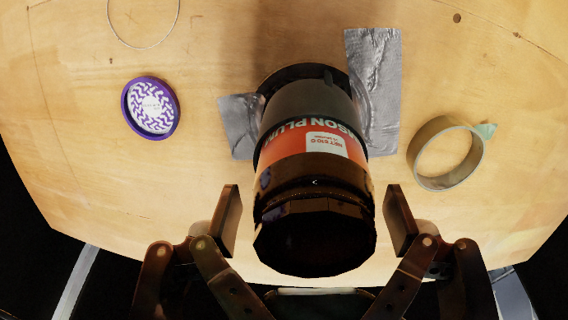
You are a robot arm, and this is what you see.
| fingertip-to-tape roll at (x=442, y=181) distance | 0.181 m |
| the dark holder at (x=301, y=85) distance from fingertips | 0.075 m |
| fingertips to the jar lid | 0.172 m |
| measured depth of the point at (x=156, y=11) | 0.171 m |
| gripper advance to level with the point at (x=469, y=95) | 0.088 m |
| lateral correction for the point at (x=373, y=46) | Right |
| the point at (x=469, y=95) L-R distance from jaws | Right 0.158 m |
